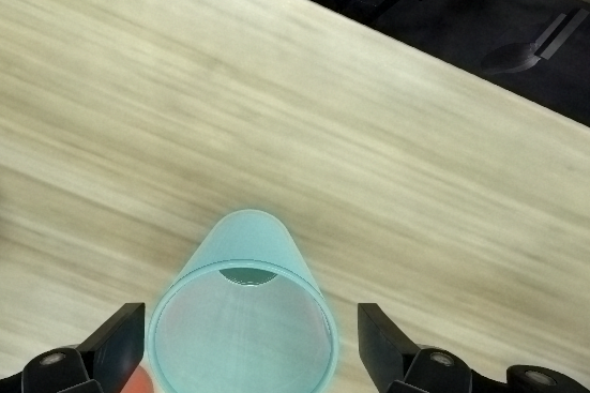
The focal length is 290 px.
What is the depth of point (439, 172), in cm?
18.5
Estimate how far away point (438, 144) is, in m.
0.18
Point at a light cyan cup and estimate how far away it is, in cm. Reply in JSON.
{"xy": [267, 333], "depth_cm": 15.9}
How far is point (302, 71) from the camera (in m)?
0.17
